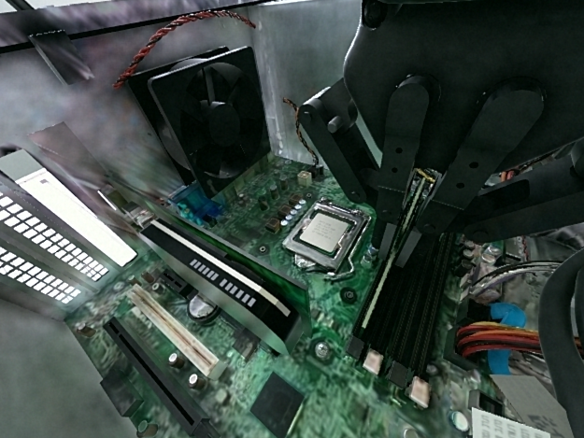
**Question:** Please tell me the depth of the processor at 320,228 as seen from the camera.
**Answer:** Somewhere near 18.1 centimeters.

**Question:** What's the depth to the graphics card at 234,275?
**Answer:** Close to 8.6 centimeters.

**Question:** What's the as-the-crow-flies distance from the processor at 320,228 to the graphics card at 234,275?
**Answer:** They're about 10.6 centimeters apart.

**Question:** How far off is the green memory module at 406,220 from whoever took this picture?
**Answer:** 15.0 centimeters or so.

